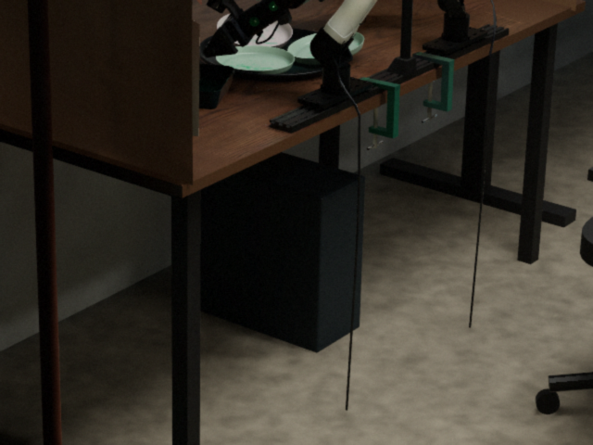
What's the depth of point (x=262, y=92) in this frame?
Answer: Approximately 4.24 m
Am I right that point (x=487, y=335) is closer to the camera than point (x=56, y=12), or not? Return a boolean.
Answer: False
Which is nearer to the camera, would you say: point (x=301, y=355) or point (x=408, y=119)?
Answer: Point (x=301, y=355)
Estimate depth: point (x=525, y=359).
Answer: Approximately 4.67 m
